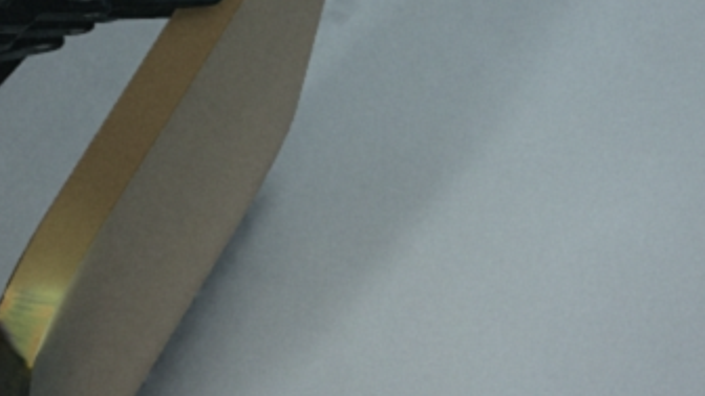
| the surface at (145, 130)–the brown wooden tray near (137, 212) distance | 5cm |
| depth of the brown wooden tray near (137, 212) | 126cm |
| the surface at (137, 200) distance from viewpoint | 125cm |
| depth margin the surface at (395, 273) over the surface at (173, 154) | 27cm |
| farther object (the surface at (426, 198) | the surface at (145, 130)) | the surface at (426, 198) |
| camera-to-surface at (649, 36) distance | 159cm |
